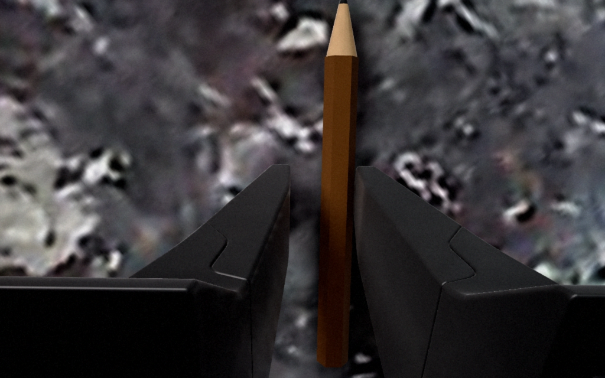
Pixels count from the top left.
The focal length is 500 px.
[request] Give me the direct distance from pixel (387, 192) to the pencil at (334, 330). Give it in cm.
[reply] 3.9 cm.
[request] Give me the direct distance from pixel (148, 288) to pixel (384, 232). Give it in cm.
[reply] 5.4 cm.
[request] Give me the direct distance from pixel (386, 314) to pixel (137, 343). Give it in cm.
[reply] 5.5 cm.
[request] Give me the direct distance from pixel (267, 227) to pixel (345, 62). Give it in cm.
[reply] 4.6 cm.
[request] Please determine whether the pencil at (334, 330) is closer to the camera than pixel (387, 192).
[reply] No.
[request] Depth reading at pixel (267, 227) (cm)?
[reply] 7.7 cm.
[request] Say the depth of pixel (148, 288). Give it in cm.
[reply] 3.8 cm.
